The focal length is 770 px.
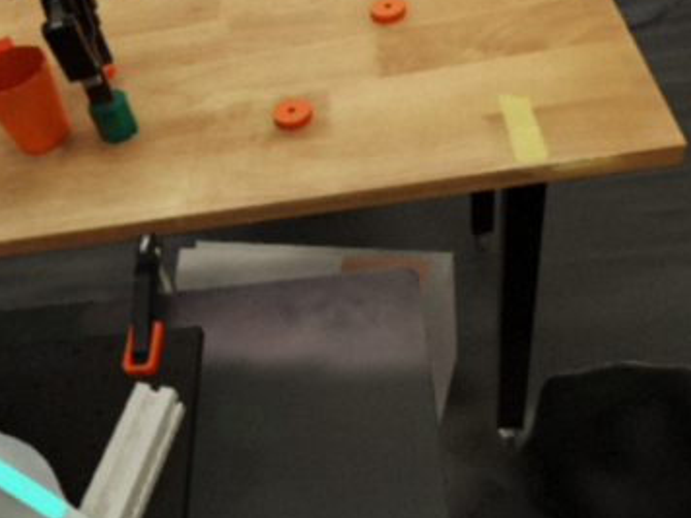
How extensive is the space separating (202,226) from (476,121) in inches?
10.05

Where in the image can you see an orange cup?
[26, 111]

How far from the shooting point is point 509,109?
0.693 metres

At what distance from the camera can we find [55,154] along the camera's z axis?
0.745 m

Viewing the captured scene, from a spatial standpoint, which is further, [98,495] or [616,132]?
[616,132]

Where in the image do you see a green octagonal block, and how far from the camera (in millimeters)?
[121, 129], 730 millimeters

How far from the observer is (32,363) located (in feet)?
1.707

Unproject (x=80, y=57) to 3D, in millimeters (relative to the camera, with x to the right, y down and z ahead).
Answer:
(-219, -167, 623)

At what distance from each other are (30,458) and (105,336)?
5.06 inches

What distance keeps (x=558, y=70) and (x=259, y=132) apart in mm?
274

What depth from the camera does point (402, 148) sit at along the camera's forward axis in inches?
26.76

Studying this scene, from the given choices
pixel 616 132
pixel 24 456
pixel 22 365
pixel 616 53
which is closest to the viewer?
pixel 24 456

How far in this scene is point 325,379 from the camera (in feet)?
1.634

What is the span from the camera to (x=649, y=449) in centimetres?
111.1

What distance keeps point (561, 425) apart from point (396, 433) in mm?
787

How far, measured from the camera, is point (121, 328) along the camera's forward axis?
0.545 metres

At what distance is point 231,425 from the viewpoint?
0.483 m

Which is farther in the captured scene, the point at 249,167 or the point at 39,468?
the point at 249,167

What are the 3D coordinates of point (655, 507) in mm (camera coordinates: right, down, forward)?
(416, 337, 1086)

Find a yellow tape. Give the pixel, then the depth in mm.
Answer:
[528,156], 652 mm
